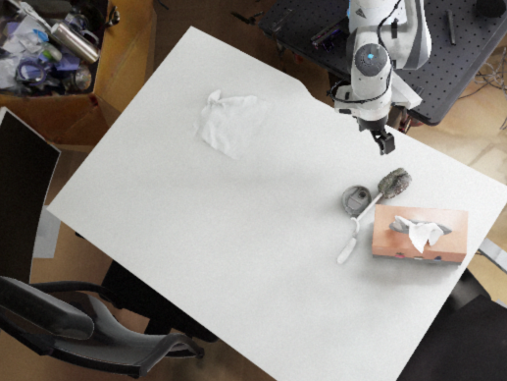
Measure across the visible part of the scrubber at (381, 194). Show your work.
Actual span ~ 20.4 cm
Edge pixels: (353, 220), (407, 171)
Apparent span = sqrt((407 - 353)**2 + (220 - 171)**2) = 73 px
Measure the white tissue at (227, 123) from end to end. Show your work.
Actual span ~ 19.3 cm
Edge pixels: (213, 147), (244, 97)
Apparent span = sqrt((244 - 213)**2 + (147 - 97)**2) = 59 px
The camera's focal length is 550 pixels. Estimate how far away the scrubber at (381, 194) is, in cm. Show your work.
Depth = focal length * actual span / apparent span = 550 * 20.4 / 73 = 153.7 cm
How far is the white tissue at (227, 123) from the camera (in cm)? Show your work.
Depth = focal length * actual span / apparent span = 550 * 19.3 / 59 = 179.9 cm
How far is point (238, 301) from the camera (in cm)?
155.8
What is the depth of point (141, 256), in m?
1.659
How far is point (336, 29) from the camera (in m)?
1.714
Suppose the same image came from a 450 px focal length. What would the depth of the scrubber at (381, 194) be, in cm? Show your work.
Depth = focal length * actual span / apparent span = 450 * 20.4 / 73 = 125.8 cm
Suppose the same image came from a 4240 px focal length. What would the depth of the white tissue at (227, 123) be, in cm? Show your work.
Depth = focal length * actual span / apparent span = 4240 * 19.3 / 59 = 1387.0 cm
